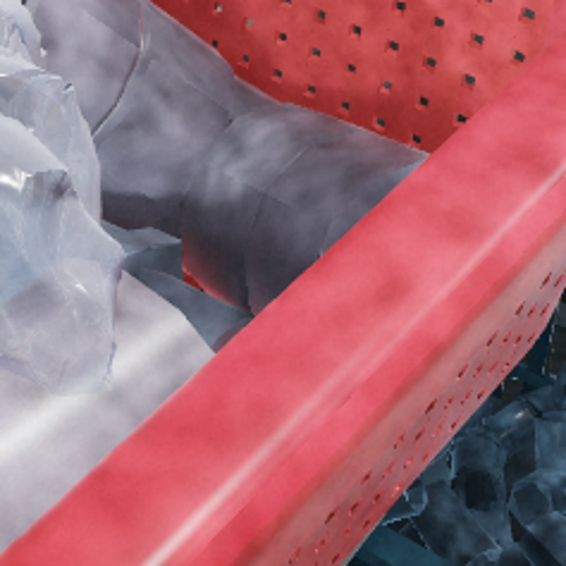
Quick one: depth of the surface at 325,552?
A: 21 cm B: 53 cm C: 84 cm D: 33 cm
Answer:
A: 21 cm
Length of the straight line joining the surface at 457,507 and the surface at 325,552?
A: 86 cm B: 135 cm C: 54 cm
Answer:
C: 54 cm
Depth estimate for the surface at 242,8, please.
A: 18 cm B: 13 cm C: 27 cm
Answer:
C: 27 cm
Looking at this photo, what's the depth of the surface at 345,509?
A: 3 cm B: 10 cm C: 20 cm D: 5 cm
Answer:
C: 20 cm
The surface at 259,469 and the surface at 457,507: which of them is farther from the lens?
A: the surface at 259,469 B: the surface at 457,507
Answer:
B: the surface at 457,507
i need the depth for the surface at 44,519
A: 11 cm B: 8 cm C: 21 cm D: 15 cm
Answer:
A: 11 cm
